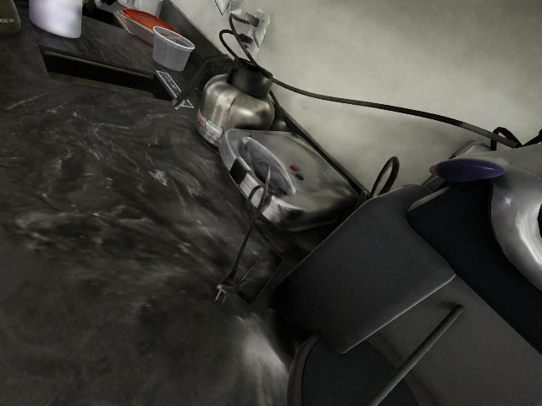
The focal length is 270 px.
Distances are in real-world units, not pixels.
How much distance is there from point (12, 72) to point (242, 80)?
38.3 cm

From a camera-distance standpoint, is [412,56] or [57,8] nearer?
[412,56]

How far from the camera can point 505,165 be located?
0.579 feet

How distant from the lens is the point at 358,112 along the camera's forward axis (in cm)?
54.2

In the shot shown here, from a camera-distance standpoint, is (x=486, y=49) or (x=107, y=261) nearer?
(x=107, y=261)

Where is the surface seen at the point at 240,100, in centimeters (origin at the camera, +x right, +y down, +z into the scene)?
(-6.0, -19.8, 51.3)

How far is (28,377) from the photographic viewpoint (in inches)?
7.84

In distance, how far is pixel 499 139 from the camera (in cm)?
33.0

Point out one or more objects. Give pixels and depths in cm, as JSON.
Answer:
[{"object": "cord", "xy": [240, 20], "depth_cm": 66.1}, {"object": "clear plastic tub", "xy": [176, 52], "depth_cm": 75.3}, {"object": "silver thermal carafe", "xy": [250, 101], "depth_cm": 52.1}]

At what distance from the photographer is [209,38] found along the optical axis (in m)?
0.88

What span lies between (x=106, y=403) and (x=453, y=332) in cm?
34.4

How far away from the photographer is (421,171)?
0.47 m

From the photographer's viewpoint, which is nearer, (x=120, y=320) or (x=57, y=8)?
(x=120, y=320)

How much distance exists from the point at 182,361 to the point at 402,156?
1.536ft

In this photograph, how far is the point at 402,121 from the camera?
1.592 feet

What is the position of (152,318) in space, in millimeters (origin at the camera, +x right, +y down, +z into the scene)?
(-120, 117, 269)

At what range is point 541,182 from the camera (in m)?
0.15

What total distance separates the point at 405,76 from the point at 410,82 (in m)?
0.01
